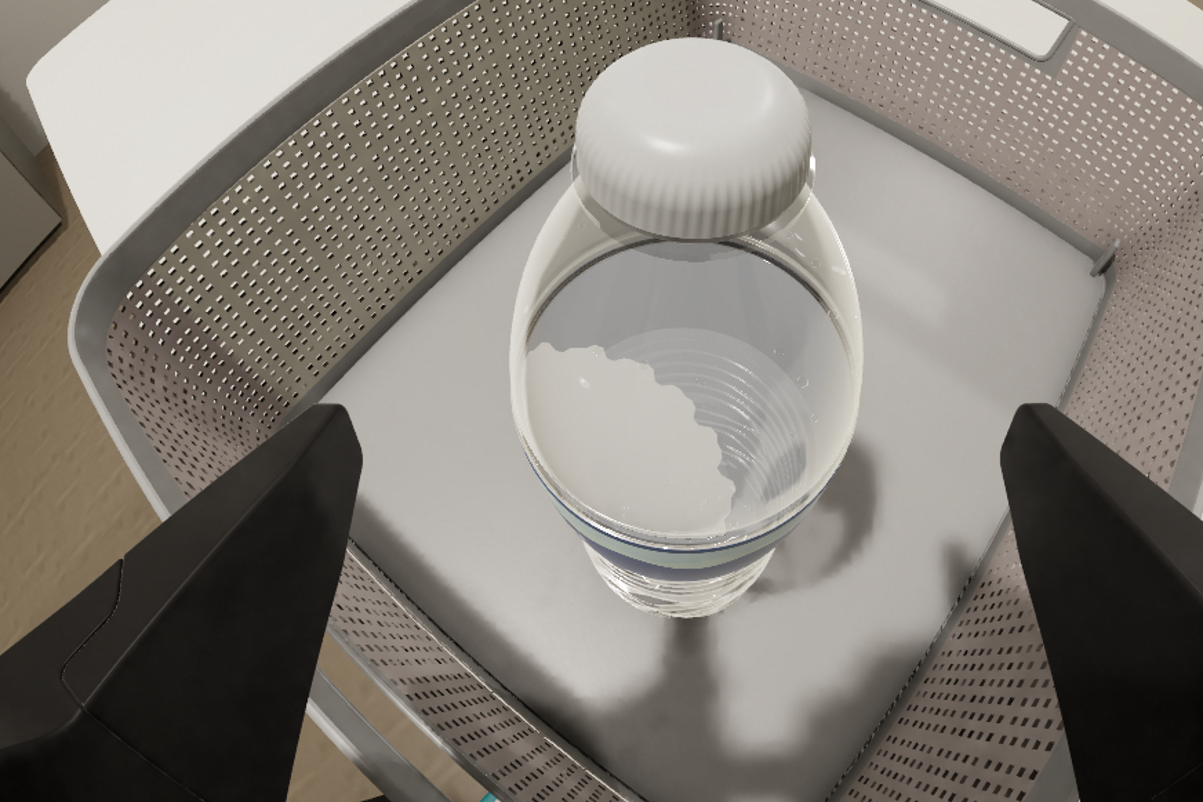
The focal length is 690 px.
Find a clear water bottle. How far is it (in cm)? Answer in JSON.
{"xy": [628, 392], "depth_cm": 8.6}
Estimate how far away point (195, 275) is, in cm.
19.9
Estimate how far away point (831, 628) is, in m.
0.234
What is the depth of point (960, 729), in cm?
16.6
